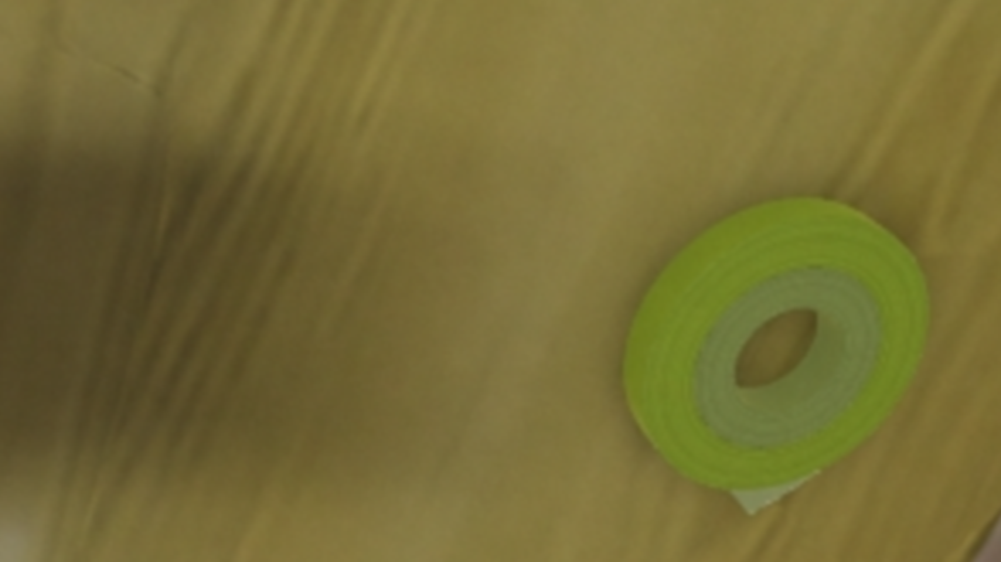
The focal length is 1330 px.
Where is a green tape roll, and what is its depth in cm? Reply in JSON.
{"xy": [743, 260], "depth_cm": 27.4}
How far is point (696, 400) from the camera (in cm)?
28.8
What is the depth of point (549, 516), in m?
0.307
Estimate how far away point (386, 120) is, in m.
0.251
